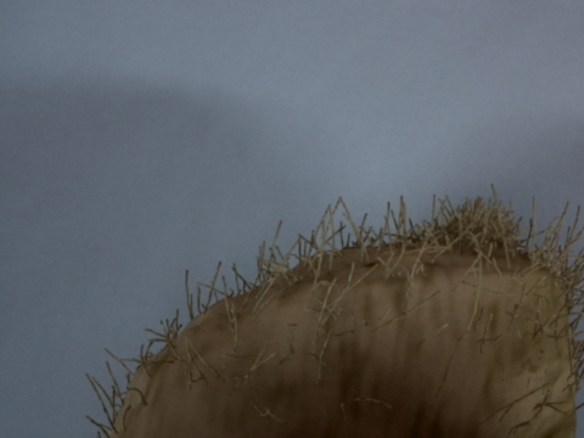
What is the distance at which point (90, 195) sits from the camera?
0.532 feet

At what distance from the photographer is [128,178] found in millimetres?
162

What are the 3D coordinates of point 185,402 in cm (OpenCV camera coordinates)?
(-1.1, 1.8, 8.0)

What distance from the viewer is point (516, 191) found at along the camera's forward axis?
155mm

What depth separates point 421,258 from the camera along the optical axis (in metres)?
0.089

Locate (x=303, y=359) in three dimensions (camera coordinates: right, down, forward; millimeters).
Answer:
(1, 14, 81)

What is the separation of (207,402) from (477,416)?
3.1cm

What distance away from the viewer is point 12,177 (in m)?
0.164

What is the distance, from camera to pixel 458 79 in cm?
15.9

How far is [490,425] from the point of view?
0.289ft

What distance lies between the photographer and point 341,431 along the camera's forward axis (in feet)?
0.268

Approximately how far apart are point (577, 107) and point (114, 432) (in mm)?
114

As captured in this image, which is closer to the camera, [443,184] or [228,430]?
[228,430]

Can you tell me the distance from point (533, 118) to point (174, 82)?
2.90 inches

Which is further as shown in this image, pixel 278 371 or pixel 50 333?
pixel 50 333

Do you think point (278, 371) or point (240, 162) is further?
point (240, 162)
